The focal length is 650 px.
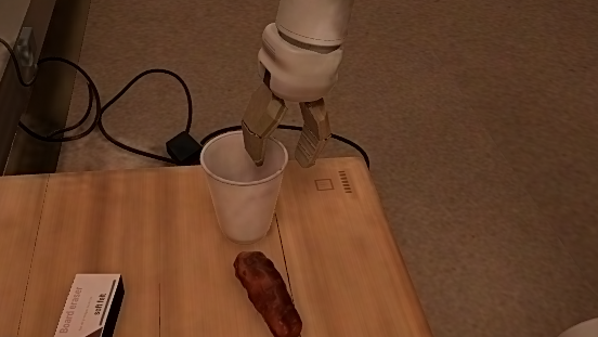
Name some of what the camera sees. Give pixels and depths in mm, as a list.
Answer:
- whitish cup (238, 198): 761 mm
- reddish brown bumpy bar (258, 277): 752 mm

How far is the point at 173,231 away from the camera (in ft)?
2.781

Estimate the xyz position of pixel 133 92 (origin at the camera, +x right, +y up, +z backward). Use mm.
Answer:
(-492, 226, -1936)

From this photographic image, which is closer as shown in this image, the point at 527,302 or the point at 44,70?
the point at 527,302

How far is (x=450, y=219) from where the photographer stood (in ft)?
5.118

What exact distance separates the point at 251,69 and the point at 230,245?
1.305 m

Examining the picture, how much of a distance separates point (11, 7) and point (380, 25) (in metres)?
1.304

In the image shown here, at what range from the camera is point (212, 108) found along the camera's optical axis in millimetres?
1886

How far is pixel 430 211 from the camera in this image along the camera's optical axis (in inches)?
62.13

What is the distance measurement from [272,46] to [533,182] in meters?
1.187

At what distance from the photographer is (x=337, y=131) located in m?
1.824

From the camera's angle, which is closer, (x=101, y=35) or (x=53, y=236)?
(x=53, y=236)

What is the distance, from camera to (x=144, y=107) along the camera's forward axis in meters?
1.875

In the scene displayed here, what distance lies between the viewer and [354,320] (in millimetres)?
749

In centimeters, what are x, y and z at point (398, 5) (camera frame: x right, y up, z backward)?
(38.0, 62.3, -249.4)

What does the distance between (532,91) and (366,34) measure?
0.601 meters

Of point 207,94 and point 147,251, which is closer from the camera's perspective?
point 147,251

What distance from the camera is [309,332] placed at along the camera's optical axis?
73.3cm
